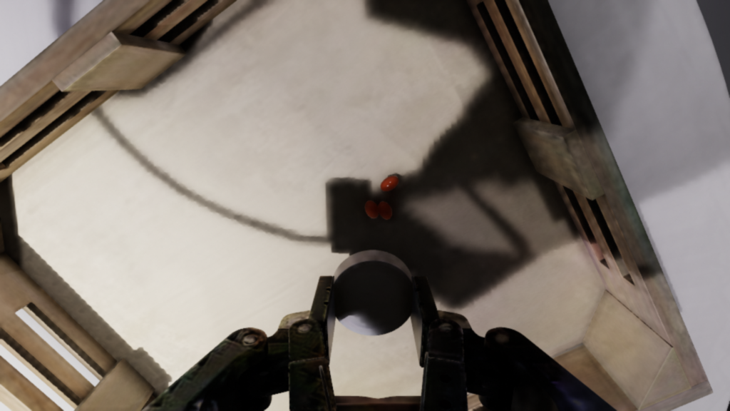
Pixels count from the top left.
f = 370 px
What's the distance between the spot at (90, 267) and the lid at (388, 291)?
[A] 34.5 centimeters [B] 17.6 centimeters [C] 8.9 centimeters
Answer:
B
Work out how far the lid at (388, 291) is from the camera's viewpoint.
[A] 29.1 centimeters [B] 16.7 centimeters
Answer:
B
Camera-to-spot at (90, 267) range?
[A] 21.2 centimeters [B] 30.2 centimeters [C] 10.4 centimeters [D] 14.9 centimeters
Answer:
A
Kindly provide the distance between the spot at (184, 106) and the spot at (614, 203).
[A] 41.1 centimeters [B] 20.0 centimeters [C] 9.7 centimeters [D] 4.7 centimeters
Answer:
B
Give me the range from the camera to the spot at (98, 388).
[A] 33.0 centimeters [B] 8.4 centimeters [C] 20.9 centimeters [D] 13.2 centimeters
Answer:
C
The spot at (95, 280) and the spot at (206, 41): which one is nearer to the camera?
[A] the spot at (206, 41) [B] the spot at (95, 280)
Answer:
A
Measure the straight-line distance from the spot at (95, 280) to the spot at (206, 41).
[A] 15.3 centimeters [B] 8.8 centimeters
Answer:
A
